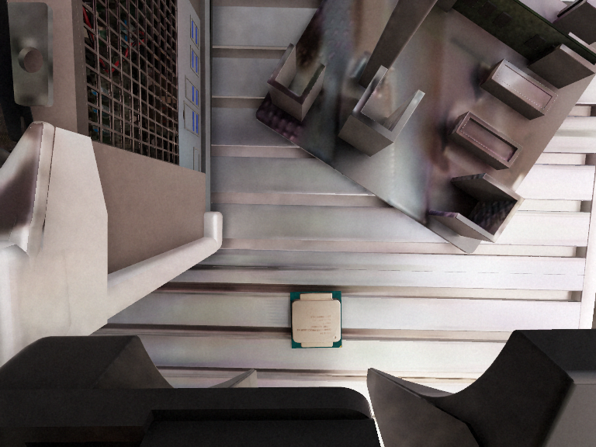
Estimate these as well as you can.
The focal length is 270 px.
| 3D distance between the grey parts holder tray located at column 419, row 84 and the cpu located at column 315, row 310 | 209 mm. |
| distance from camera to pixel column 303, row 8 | 221 mm. |
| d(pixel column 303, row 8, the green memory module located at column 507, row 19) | 153 mm. |
